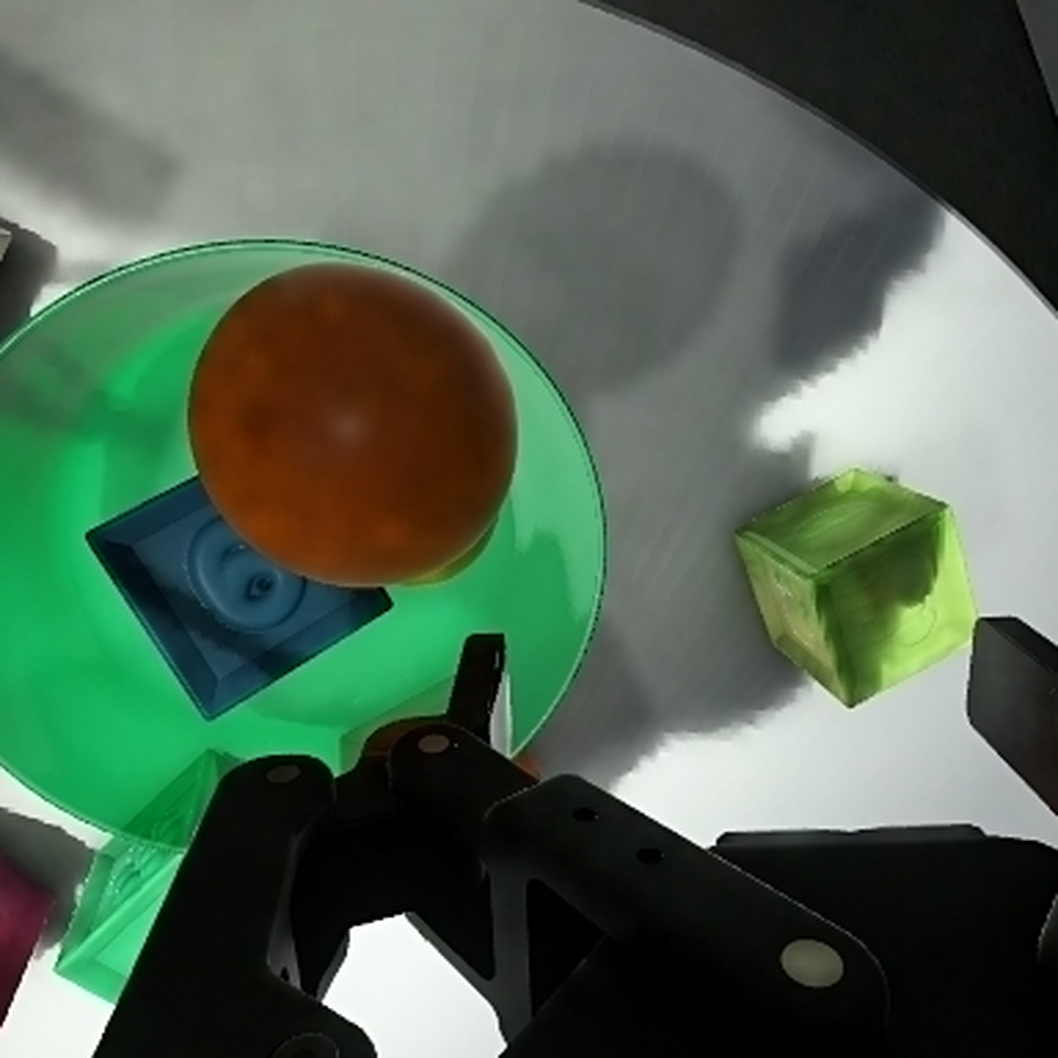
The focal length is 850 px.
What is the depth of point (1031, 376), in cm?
33.2
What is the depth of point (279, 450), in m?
0.156
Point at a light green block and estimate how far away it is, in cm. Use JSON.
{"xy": [872, 604], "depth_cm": 28.2}
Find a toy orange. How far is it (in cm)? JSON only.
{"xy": [320, 478], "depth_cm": 15.7}
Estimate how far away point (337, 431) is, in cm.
15.4
